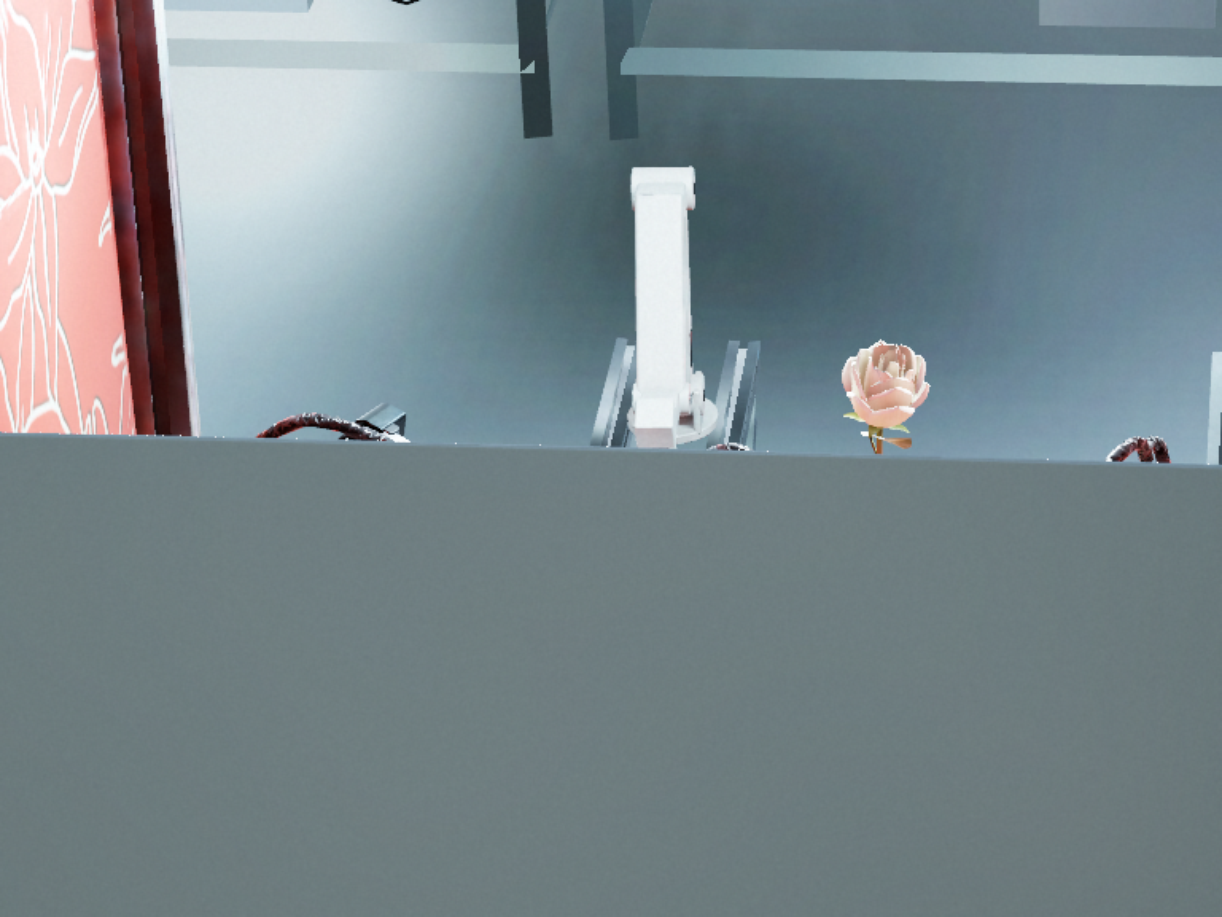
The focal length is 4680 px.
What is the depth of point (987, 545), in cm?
239.8
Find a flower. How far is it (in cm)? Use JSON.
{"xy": [883, 373], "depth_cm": 306.6}
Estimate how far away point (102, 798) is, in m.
2.556
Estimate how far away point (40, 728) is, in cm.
253.7
